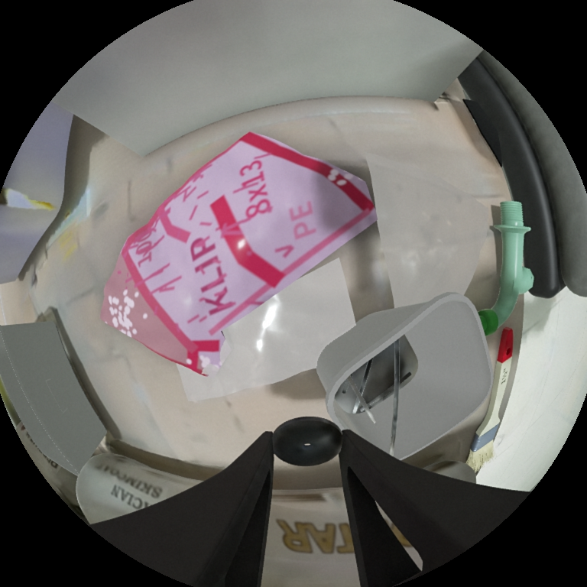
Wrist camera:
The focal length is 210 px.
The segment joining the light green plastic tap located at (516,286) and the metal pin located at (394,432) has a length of 14.1 cm.
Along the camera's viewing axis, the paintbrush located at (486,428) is 13.0 cm out.
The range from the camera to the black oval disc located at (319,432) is 6.3 cm.
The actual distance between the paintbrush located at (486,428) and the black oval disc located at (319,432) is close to 23.3 cm.
